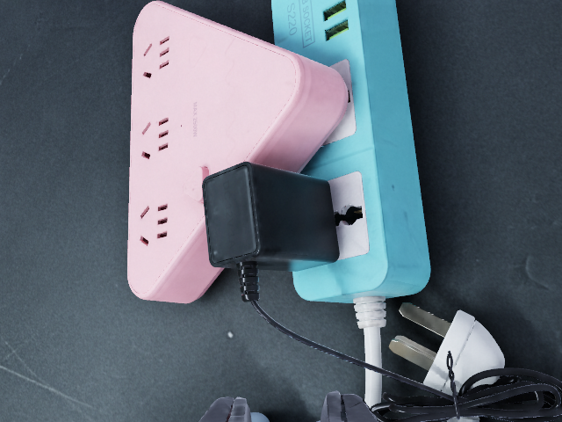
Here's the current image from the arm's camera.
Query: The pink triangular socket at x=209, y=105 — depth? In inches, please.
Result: 10.9
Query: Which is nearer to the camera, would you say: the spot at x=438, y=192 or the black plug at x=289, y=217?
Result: black plug at x=289, y=217
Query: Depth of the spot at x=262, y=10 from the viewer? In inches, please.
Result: 13.4
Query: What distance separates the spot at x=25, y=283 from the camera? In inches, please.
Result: 14.2
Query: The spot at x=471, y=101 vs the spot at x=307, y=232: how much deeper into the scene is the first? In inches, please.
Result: 1.9
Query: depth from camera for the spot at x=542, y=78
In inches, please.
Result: 11.0
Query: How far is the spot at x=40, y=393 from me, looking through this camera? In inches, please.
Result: 13.4
